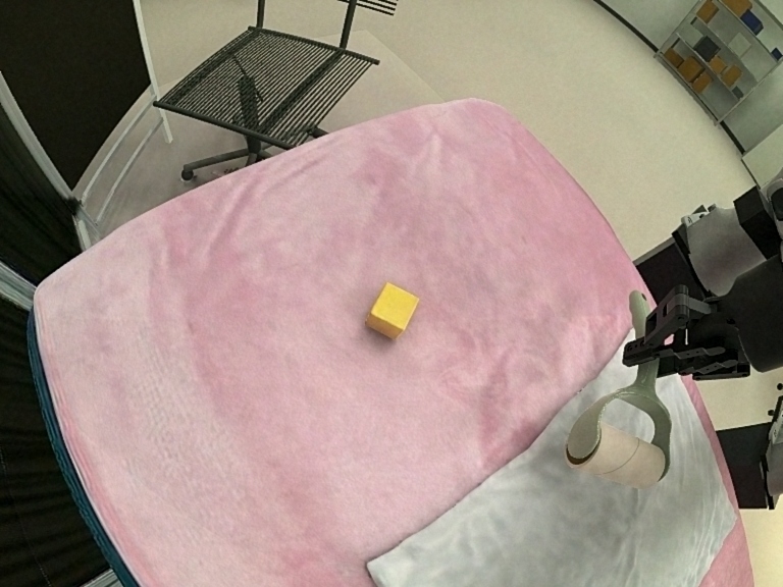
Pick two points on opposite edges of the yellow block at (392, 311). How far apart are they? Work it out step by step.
Physical size ≈ 3.0 cm
Edge pixels: (375, 303), (408, 319)
Apparent size = √((408 − 375)² + (319 − 303)²) = 37 px
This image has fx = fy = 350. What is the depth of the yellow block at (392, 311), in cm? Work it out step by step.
Distance = focal length × physical size / apparent size = 350 × 3.0 / 37 = 28.4 cm
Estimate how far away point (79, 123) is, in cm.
60.5
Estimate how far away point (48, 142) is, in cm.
51.8
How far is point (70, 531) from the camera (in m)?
0.301
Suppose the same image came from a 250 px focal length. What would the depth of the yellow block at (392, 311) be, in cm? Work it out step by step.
Distance = focal length × physical size / apparent size = 250 × 3.0 / 37 = 20.3 cm
